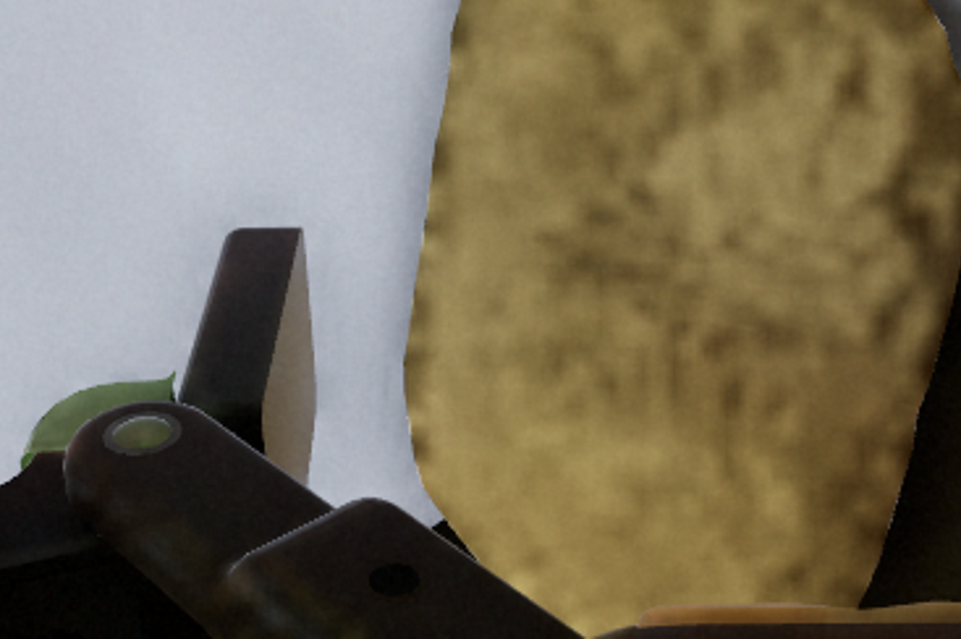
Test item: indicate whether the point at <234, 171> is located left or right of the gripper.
left
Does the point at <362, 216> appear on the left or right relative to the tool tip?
left
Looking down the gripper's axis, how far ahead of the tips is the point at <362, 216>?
0.4in
